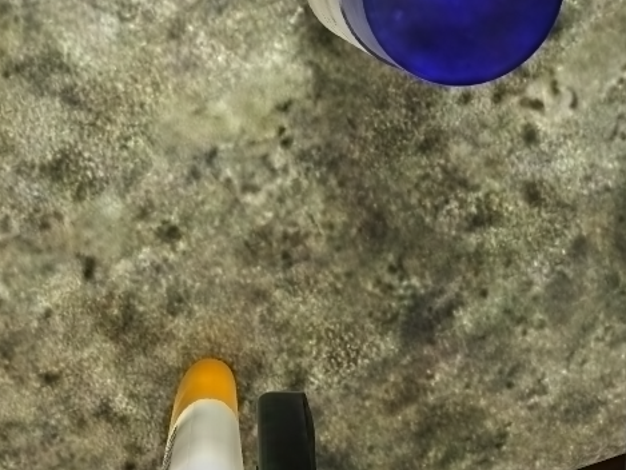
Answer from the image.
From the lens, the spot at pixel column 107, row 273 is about 32.0 cm away.
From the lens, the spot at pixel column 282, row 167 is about 31.6 cm away.
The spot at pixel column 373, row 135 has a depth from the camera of 31.6 cm.
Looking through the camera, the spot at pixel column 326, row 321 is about 32.9 cm away.
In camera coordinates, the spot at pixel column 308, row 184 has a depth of 31.8 cm.
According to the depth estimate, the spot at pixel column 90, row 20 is 30.2 cm from the camera.
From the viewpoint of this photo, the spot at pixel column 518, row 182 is 32.3 cm away.
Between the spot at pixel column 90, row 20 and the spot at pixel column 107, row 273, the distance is 7.3 cm.
